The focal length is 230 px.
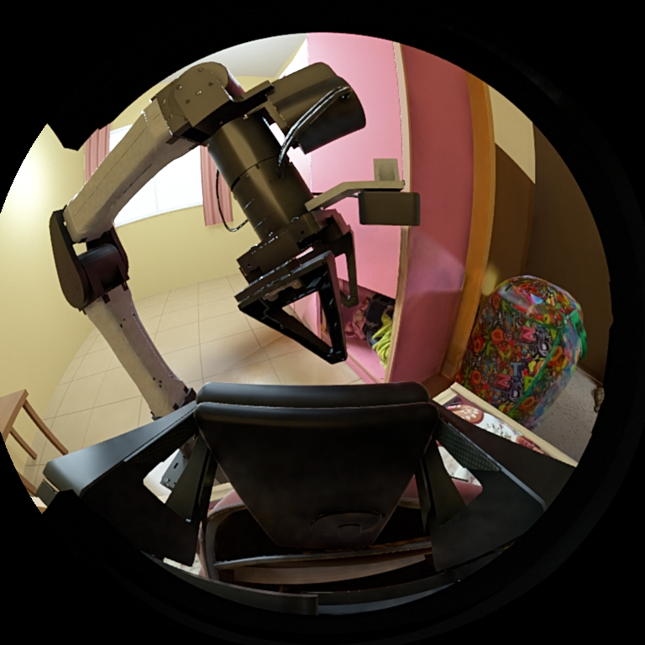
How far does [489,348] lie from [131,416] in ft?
5.283

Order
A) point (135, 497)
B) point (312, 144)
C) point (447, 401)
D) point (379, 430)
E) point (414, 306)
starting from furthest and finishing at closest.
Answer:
point (414, 306) > point (447, 401) > point (312, 144) > point (379, 430) > point (135, 497)

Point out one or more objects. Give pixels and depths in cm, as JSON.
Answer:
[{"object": "colourful patterned bag", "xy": [544, 338], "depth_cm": 45.8}]

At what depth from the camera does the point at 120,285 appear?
224 mm

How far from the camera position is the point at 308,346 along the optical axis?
0.169 meters

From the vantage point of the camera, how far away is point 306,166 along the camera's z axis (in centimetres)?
94.0

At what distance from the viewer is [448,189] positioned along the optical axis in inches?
25.29

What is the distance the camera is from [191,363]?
1253 millimetres

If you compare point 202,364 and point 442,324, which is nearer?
point 442,324

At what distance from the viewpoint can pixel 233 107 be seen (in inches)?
4.59

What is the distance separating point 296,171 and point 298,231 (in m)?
0.066

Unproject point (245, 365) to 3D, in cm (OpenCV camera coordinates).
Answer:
(-42.8, 24.1, 124.2)

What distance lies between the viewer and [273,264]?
5.80 inches

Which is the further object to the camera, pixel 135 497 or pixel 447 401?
pixel 447 401

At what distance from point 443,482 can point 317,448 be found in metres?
0.055

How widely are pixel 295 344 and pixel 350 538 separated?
1.310 meters

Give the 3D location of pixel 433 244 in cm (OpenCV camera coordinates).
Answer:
(38.2, -26.7, 71.3)

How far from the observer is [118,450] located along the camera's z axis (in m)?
0.040
